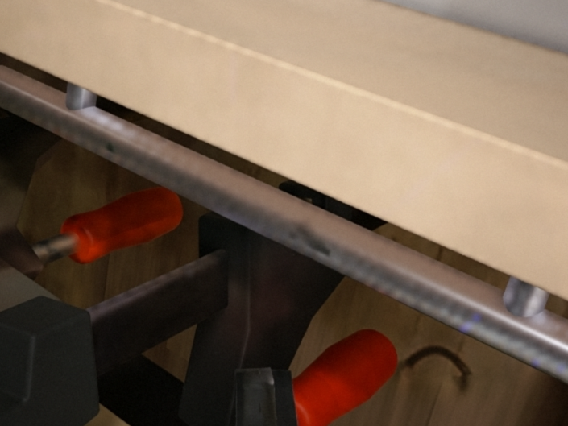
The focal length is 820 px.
**Work out how far the surface at (484, 116) is from the camera's viewpoint. Answer in a sentence.**
The estimated depth of the surface at (484, 116) from the camera is 12.3 cm.

**distance from the surface at (277, 200) to the surface at (327, 294)? Answer in a sentence.**
Going straight from the surface at (277, 200) to the surface at (327, 294) covers 9.7 cm.

**Could you tell me how far apart the surface at (178, 257) and the surface at (456, 238) really are? Answer in a sentence.**
The segment joining the surface at (178, 257) and the surface at (456, 238) has a length of 120.7 cm.

**distance camera the surface at (456, 238)
Answer in a sentence.**
In camera coordinates, the surface at (456, 238) has a depth of 11.9 cm.

